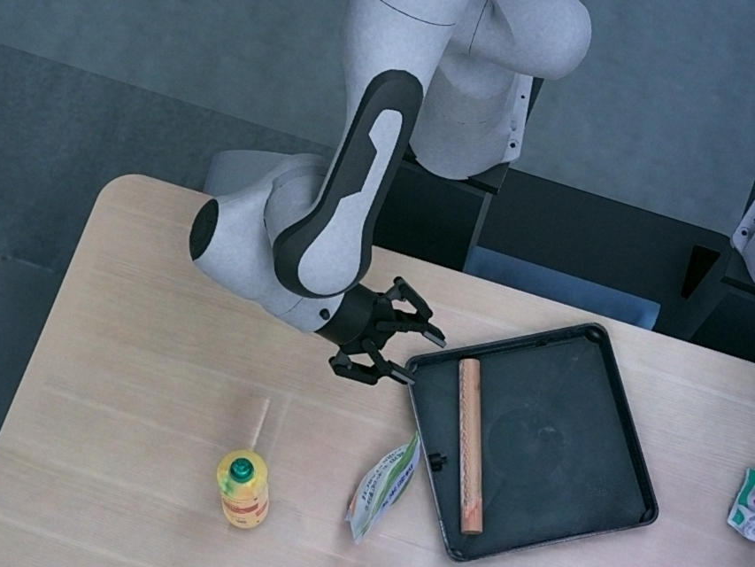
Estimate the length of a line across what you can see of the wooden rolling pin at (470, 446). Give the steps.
Physical size ≈ 23.3 cm
Edge pixels: (469, 358), (471, 534)
Apparent size = √((471 − 469)² + (534 − 358)²) = 176 px
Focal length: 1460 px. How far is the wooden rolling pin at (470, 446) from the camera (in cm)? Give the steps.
Depth = focal length × physical size / apparent size = 1460 × 23.3 / 176 = 193.3 cm
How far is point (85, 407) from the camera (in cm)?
195.2
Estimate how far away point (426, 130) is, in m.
2.007
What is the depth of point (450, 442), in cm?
193.4
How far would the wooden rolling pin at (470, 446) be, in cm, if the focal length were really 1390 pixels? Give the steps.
Depth = focal length × physical size / apparent size = 1390 × 23.3 / 176 = 184.0 cm
